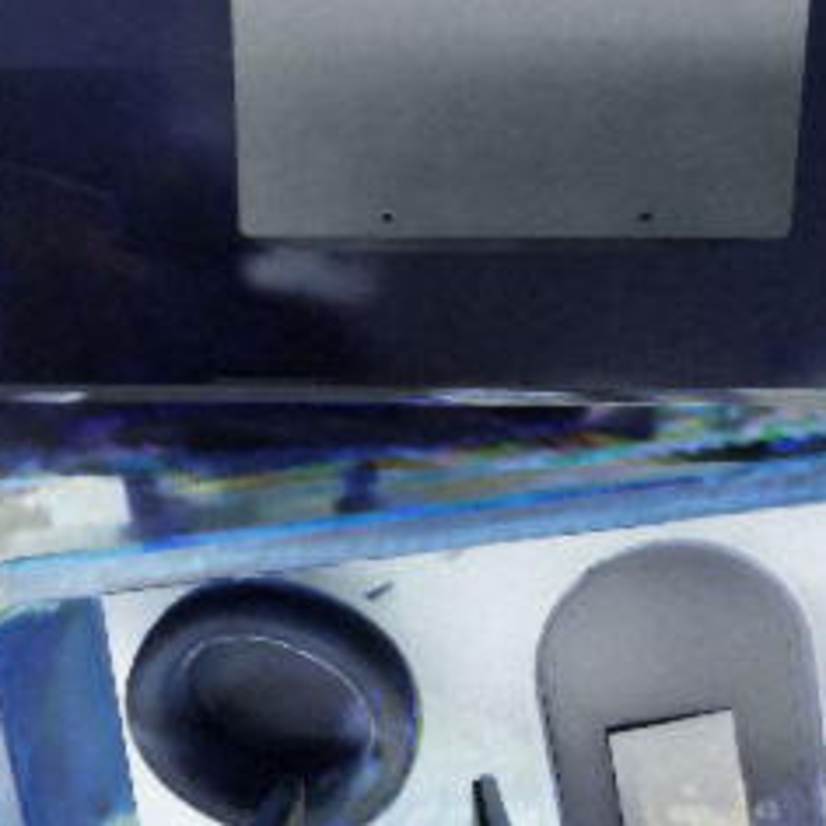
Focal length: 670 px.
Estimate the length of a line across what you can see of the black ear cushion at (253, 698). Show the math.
Actual size ≈ 9.7 cm
Edge pixels: (140, 642), (409, 776)
Size in the image = sqrt((409 - 140)^2 + (776 - 642)^2) = 301 px
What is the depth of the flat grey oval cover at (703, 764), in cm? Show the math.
Actual size ≈ 10.0 cm
Edge pixels: (553, 783), (825, 749)
Size in the image = sqrt((825 - 553)^2 + (783 - 749)^2) = 274 px
Depth = focal length * actual size / size in the image = 670 * 10.0 / 274 = 24.5 cm
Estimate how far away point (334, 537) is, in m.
0.201
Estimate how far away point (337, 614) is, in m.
0.220
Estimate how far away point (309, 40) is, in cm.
63.2
